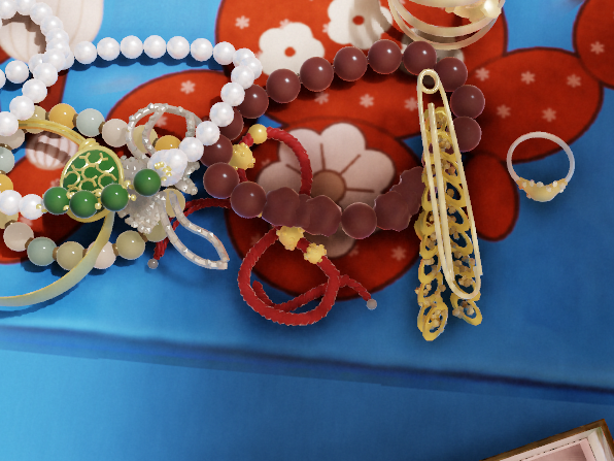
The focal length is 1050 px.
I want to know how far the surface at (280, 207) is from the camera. 32 centimetres
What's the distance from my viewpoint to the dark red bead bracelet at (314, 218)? 32 centimetres
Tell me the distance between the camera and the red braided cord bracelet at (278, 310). 32 centimetres
